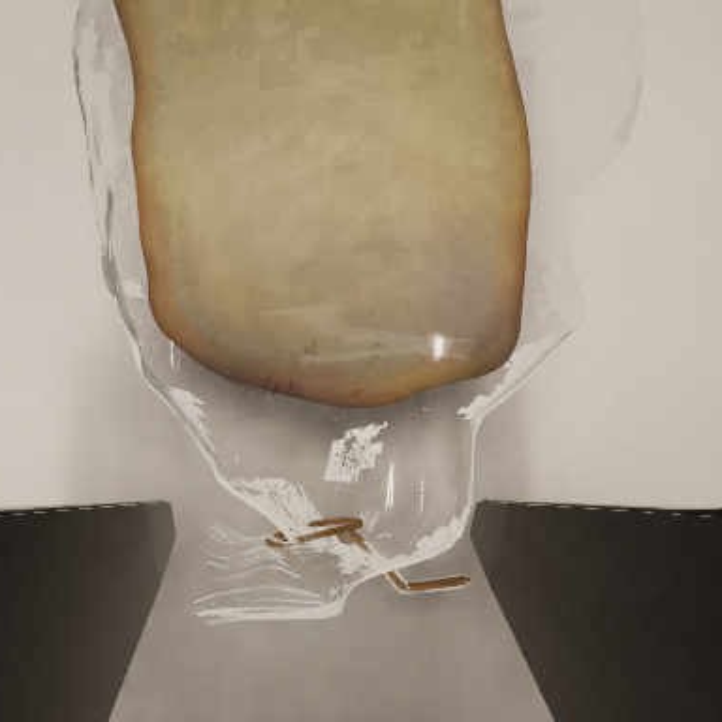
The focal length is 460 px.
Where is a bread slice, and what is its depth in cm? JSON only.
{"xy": [343, 309], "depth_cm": 10.8}
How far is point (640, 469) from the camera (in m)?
0.127
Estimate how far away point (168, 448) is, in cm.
13.6
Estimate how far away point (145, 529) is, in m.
0.094
